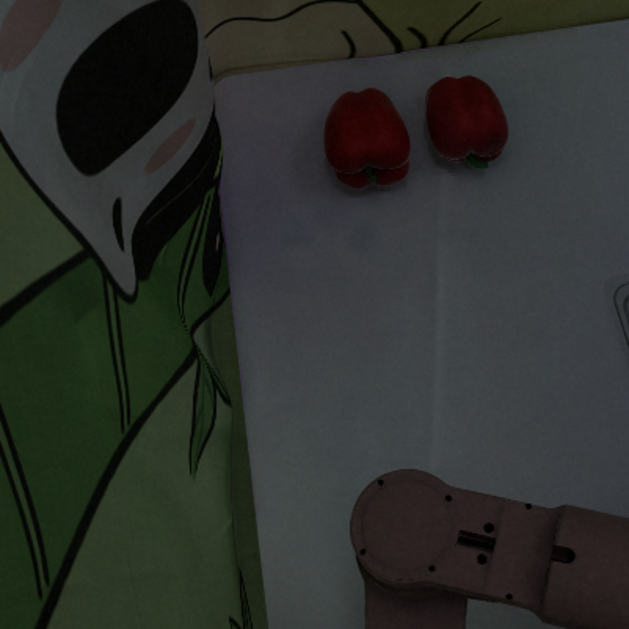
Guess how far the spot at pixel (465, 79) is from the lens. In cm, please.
108.7
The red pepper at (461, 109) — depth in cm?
106.6
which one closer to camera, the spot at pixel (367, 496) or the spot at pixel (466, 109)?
spot at pixel (367, 496)
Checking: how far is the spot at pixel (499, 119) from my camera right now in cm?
107.1
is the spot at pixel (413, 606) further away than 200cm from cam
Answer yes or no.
no
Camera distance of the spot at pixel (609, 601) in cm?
65.2
